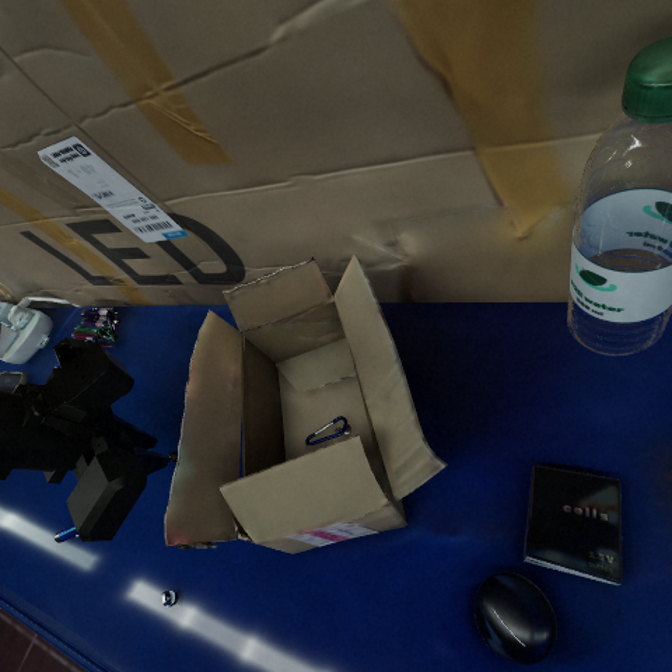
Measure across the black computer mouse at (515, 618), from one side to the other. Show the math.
True size ≈ 4.9 cm
Edge pixels: (488, 646), (542, 592)
Size in pixels = √((542 - 488)² + (646 - 592)²) = 76 px
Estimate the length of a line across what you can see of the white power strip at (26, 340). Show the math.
True size ≈ 9.5 cm
Edge pixels: (19, 363), (36, 309)
Size in pixels = √((36 - 19)² + (363 - 309)²) = 57 px
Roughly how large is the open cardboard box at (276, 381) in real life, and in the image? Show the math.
True size ≈ 22.7 cm
Edge pixels: (251, 280), (317, 547)
Size in pixels = √((317 - 251)² + (547 - 280)²) = 275 px
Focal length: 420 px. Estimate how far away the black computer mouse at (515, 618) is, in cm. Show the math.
Distance from the camera = focal length · true size / size in pixels = 420 · 4.9 / 76 = 27.1 cm
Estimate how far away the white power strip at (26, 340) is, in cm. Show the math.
Distance from the camera = focal length · true size / size in pixels = 420 · 9.5 / 57 = 70.0 cm
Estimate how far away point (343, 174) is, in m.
0.317
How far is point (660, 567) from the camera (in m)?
0.257
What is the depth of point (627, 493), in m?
0.281
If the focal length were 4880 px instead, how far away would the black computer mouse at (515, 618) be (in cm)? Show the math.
Distance from the camera = focal length · true size / size in pixels = 4880 · 4.9 / 76 = 314.6 cm
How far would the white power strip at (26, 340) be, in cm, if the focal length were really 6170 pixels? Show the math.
Distance from the camera = focal length · true size / size in pixels = 6170 · 9.5 / 57 = 1028.3 cm
